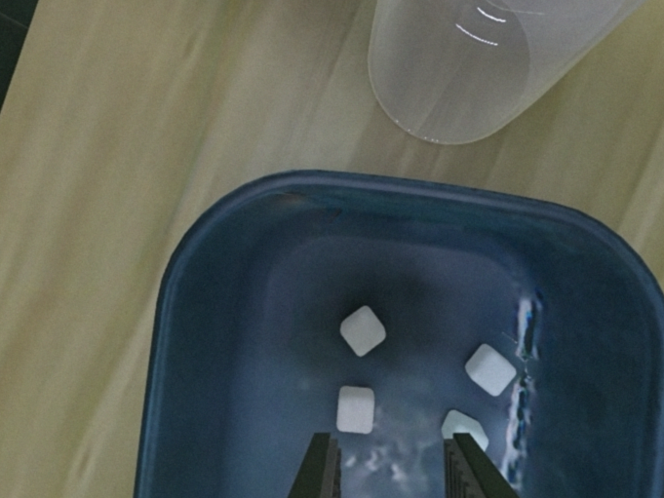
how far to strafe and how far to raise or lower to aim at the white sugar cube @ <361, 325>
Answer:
It needs 0.8 centimeters to the left and 2.9 centimeters up.
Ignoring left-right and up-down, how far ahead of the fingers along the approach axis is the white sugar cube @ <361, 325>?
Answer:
Looks like 6.4 centimeters.
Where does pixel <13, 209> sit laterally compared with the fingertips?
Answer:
Estimate: 17.9 centimeters to the left.
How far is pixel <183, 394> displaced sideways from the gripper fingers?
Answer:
It's 7.1 centimeters to the left.
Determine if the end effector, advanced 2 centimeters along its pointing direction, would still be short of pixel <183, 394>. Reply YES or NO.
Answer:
YES.
